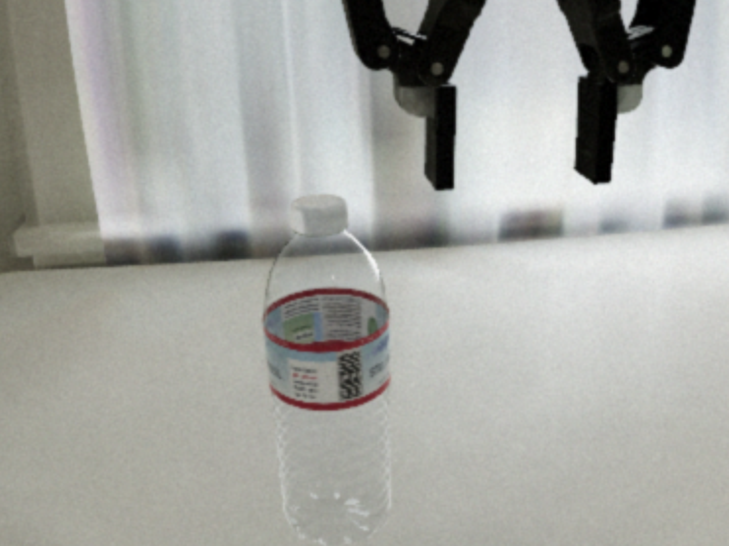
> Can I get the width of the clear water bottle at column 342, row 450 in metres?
0.060 m.
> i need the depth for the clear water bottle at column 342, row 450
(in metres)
0.364 m.
